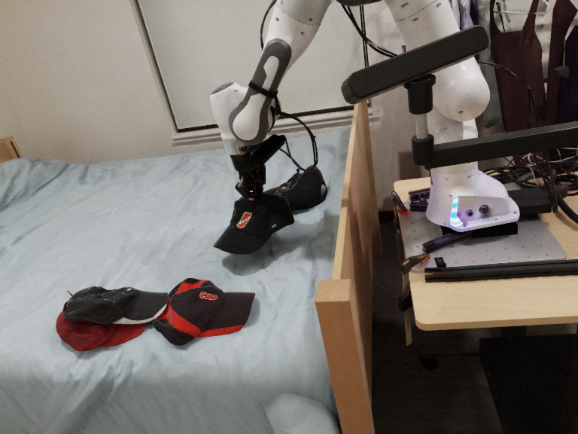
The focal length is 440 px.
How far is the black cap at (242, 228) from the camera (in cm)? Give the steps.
Actual size ≈ 24.5 cm
Edge pixels: (217, 247), (284, 197)
Size in pixels = √((284 - 217)² + (247 - 197)²) = 84 px
Distance = focal length × actual size / size in pixels = 440 × 24.5 / 84 = 128.3 cm
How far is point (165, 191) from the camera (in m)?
1.86
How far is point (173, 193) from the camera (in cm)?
183.4
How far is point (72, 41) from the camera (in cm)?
258.3
